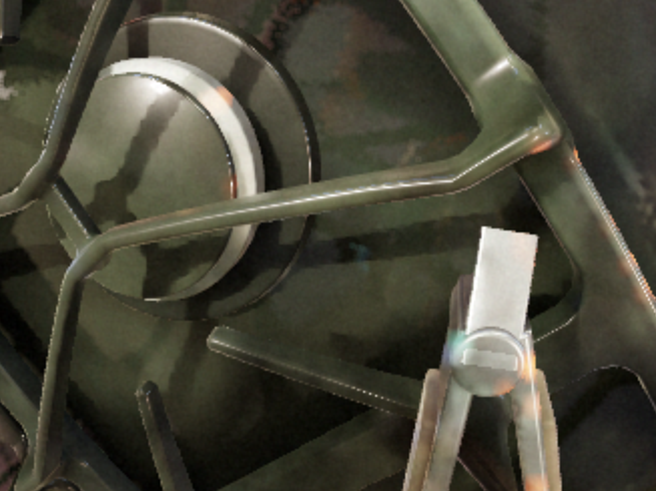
Give the depth of the spot at pixel <340, 353> relative to the camera. I need it in mm. Reply in plain English. -> The distance between the camera and the spot at pixel <340, 353> comes out to 198 millimetres.
Under 120 millimetres from the camera, the spot at pixel <157, 89>? -> no
Tell which is farther away: the spot at pixel <534, 445> or the spot at pixel <396, 261>. Reply in plain English. -> Between the spot at pixel <534, 445> and the spot at pixel <396, 261>, the more distant from the lens is the spot at pixel <396, 261>.
how far is the spot at pixel <532, 289> from the spot at pixel <534, 445> in real life
I need it in mm. Reply in plain English. -> As the crow flies, the spot at pixel <534, 445> to the spot at pixel <532, 289> is 86 millimetres.
Quick one: depth of the spot at pixel <207, 391> (mm)? Reply in plain English. -> The spot at pixel <207, 391> has a depth from the camera of 216 millimetres.
Say the depth of the spot at pixel <424, 113>. I need it in mm. Reply in plain English. -> The distance between the lens and the spot at pixel <424, 113> is 166 millimetres.
If you stretched a string from the spot at pixel <424, 113> straight to the spot at pixel <396, 261>, how long would it be (mm)? Reply in plain English. -> The vector from the spot at pixel <424, 113> to the spot at pixel <396, 261> has a length of 48 millimetres.
